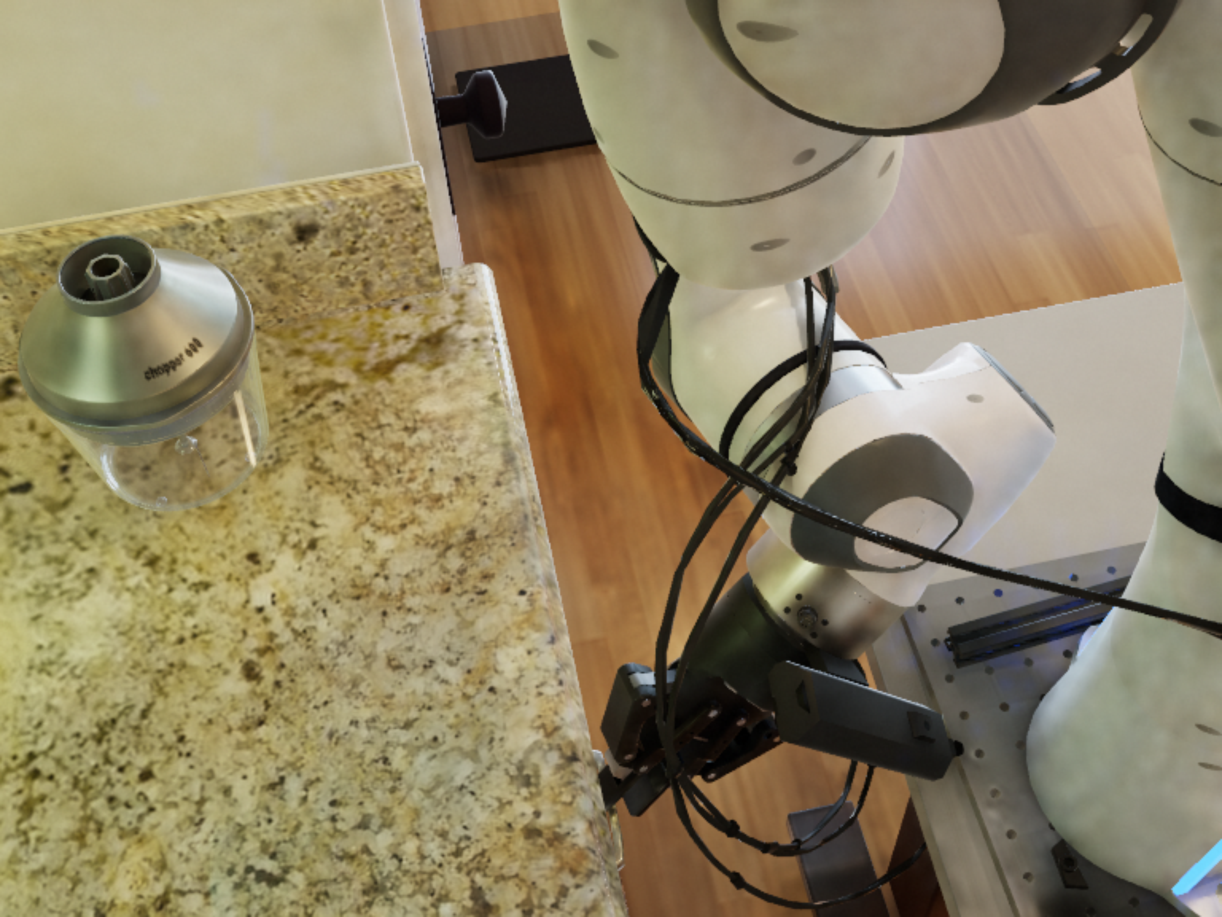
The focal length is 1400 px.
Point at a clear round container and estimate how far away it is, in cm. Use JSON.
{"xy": [166, 476], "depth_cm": 84.7}
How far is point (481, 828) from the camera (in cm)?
76.1
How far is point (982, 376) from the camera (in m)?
0.722
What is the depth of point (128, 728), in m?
0.805
